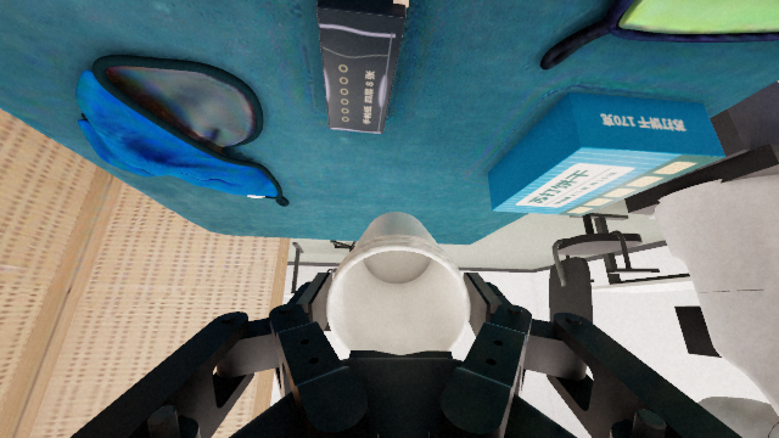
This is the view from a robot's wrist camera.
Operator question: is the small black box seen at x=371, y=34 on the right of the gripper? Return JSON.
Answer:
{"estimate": false}
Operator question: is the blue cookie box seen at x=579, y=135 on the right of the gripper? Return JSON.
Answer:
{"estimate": true}
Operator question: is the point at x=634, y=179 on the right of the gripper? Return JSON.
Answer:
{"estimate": true}
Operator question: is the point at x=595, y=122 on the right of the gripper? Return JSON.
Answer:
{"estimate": true}
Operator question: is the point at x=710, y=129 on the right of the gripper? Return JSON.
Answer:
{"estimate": true}
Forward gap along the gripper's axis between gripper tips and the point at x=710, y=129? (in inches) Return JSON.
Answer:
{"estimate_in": 4.9}
